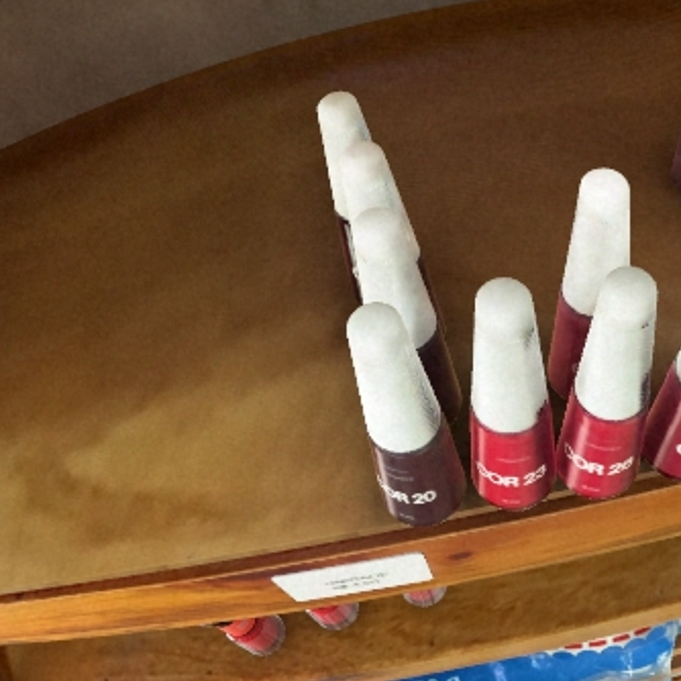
camera distance: the red polish bottle at (616,408) less than the surface at (347,571)? Answer yes or no.
yes
Looking at this photo, is the surface at (174,247) farther from the camera than the surface at (429,618)? Answer yes or no.
no
What depth would a depth sensor at the camera report for the surface at (631,461)?
17.1 centimetres
By how much does the camera's distance to the surface at (229,286) exceed its distance to the surface at (147,463)?
4.2 centimetres
Quick one: depth of the surface at (518,506)?
18.7 centimetres
